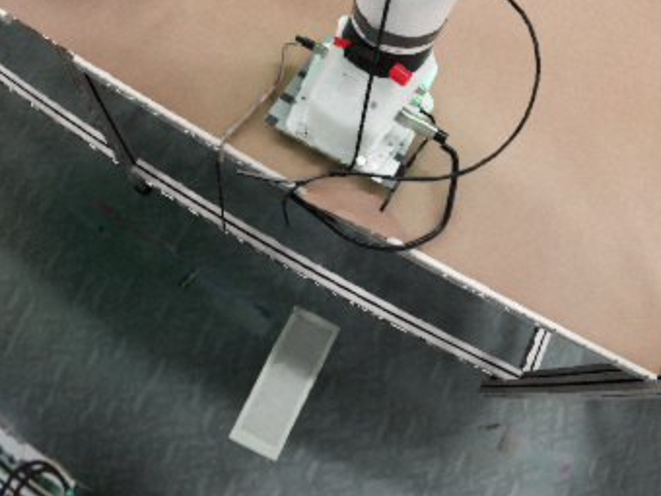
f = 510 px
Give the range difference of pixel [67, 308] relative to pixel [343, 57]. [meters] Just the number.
0.73
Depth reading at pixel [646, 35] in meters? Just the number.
0.83
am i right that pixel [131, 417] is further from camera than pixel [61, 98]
no
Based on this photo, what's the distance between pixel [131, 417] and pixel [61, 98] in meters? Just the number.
0.99
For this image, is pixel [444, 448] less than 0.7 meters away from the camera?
no
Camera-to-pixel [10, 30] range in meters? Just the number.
1.52
